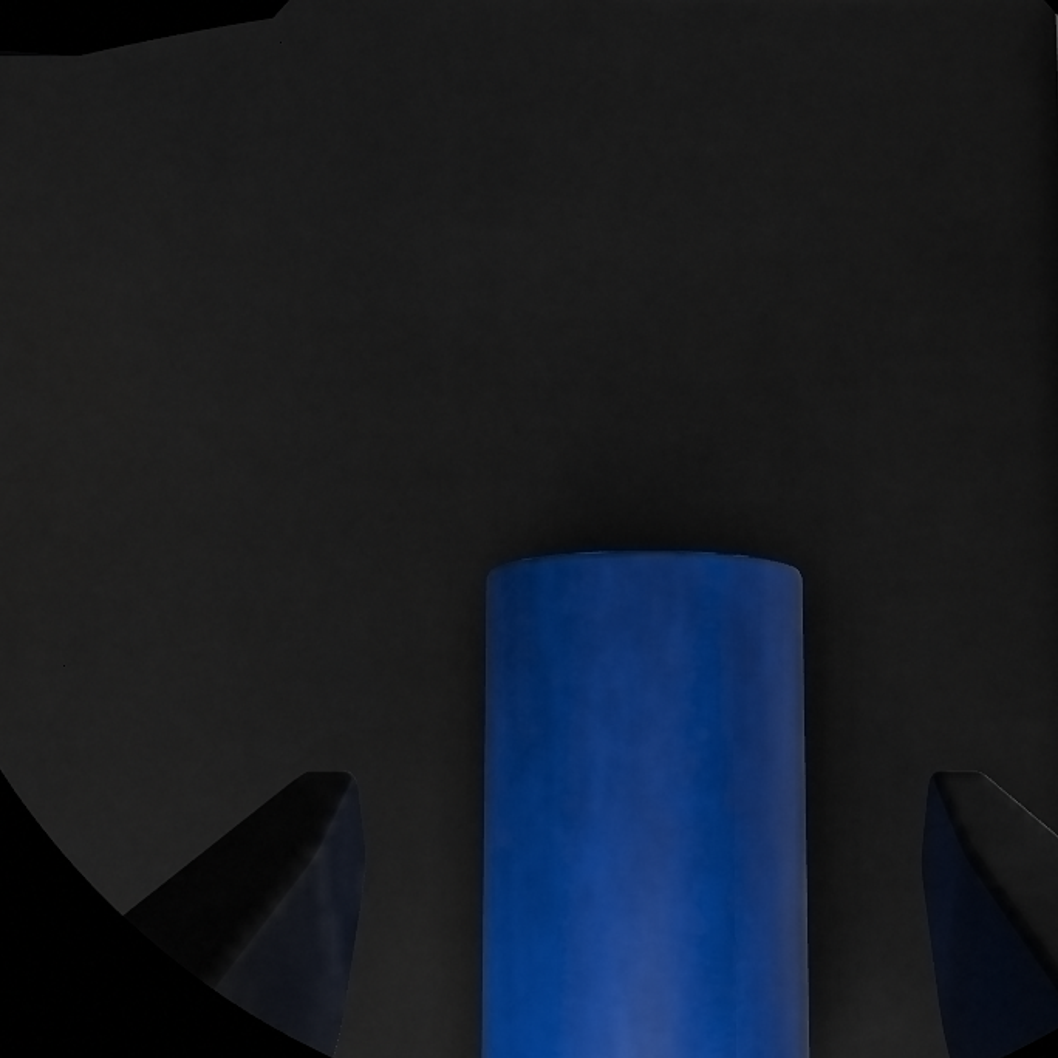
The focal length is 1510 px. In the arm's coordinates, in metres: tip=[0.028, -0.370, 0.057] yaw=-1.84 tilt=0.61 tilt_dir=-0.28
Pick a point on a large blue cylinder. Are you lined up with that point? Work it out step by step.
Large blue cylinder: at (602, 840)
Going straight down, the gripper lands at: (645, 819)
Error right in the image ≈ -0.004 m
Error up in the image ≈ -0.002 m
Image right, in the arm's axes = (cos(yaw), sin(yaw)) = (cos(-1.84), sin(-1.84)) = (-0.266, -0.964)
Image up, in the arm's axes = (-sin(yaw), cos(yaw)) = (0.964, -0.266)
Move = error right × image right + error up × image up = -0.004 × (-0.266, -0.964) + (-0.002) × (0.964, -0.266) = (-0.001, 0.004) m
New position = tip + move = (0.028, -0.370) + (-0.001, 0.004) = (0.027, -0.366) m
Length of the move = √((-0.001)² + 0.004²) = 0.004 m
Lined up (within 0.02 m)? 0.004 < 0.02, so yes
